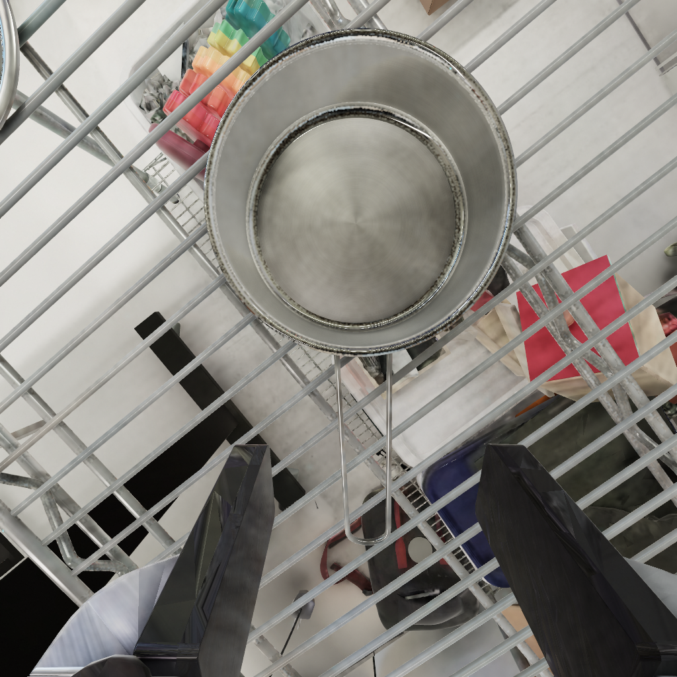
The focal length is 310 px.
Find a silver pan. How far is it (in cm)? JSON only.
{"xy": [396, 176], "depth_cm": 12.2}
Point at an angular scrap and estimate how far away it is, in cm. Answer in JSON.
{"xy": [156, 114], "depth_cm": 52.6}
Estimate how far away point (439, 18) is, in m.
0.12
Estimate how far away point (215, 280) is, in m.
0.13
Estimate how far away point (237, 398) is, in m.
0.87
